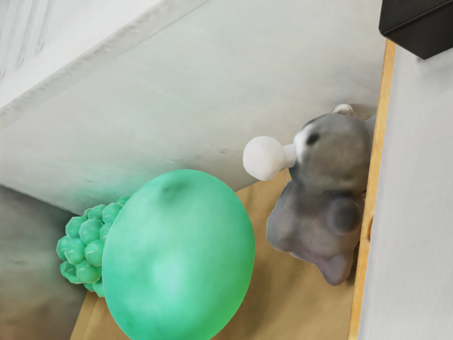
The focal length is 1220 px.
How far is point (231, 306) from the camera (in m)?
0.436
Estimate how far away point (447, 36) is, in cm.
22.1
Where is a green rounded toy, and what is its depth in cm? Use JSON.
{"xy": [160, 268], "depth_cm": 41.8}
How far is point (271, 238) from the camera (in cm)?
40.7
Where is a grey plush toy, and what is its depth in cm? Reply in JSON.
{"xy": [321, 155], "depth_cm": 39.3}
